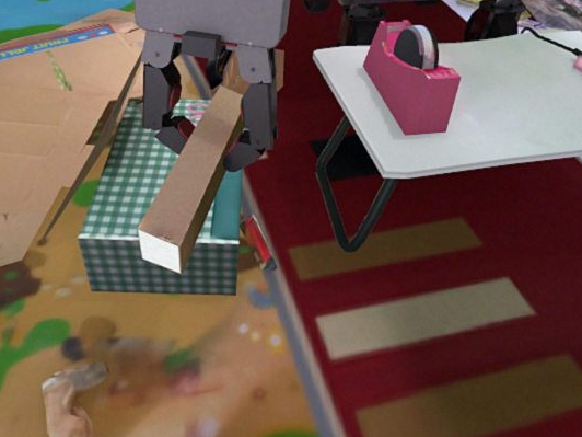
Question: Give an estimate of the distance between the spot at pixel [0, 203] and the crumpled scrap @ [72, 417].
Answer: 16.1 inches

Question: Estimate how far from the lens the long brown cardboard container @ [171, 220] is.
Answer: 21.0 inches

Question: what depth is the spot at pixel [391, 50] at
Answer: 29.0 inches

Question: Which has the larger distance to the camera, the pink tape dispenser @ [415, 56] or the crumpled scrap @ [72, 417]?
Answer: the pink tape dispenser

